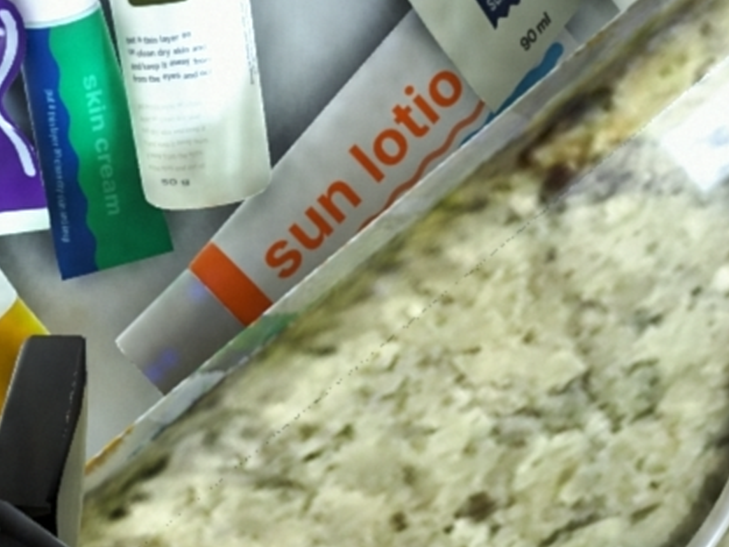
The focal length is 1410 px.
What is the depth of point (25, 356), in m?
0.146
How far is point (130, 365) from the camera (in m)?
0.428
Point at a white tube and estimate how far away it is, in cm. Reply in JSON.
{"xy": [491, 14], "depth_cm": 38.7}
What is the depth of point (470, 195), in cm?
29.5
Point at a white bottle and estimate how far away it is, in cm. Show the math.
Location: (177, 16)
Edges: (119, 55), (254, 35)
Span in the image = sqrt((254 - 119)^2 + (55 - 35)^2) = 136 px
True span: about 3.6 cm
Distance from the camera = focal length * true span / span in the image = 1410 * 3.6 / 136 = 37.3 cm
